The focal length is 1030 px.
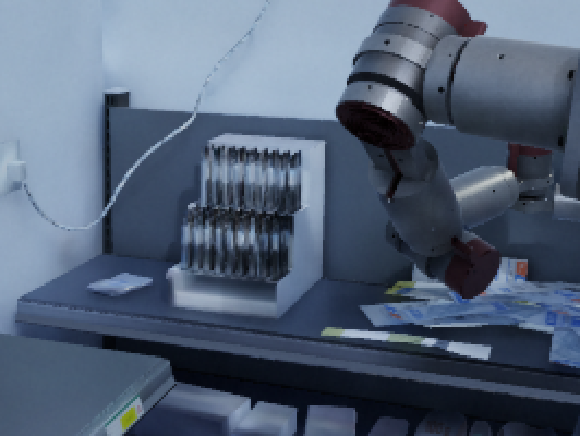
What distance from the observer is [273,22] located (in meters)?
1.853

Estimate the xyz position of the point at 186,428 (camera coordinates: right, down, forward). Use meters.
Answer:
(-0.168, 0.339, 1.661)

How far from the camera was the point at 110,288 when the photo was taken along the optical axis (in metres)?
1.723

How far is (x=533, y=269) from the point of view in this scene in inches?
68.17

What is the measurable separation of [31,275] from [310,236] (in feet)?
1.628

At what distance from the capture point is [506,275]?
173.0 centimetres

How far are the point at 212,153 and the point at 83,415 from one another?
592 millimetres

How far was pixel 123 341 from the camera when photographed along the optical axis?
2.019 metres

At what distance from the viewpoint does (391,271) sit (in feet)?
5.941

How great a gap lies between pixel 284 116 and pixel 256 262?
36.4 cm

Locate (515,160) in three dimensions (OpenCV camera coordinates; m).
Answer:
(0.318, -0.082, 1.466)

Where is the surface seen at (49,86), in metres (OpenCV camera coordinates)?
(-0.425, -0.233, 1.791)

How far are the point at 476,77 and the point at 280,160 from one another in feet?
2.218

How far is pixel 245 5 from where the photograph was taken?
1.861 m

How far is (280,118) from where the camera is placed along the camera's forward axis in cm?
181.0

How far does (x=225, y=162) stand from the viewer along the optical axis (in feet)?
5.520
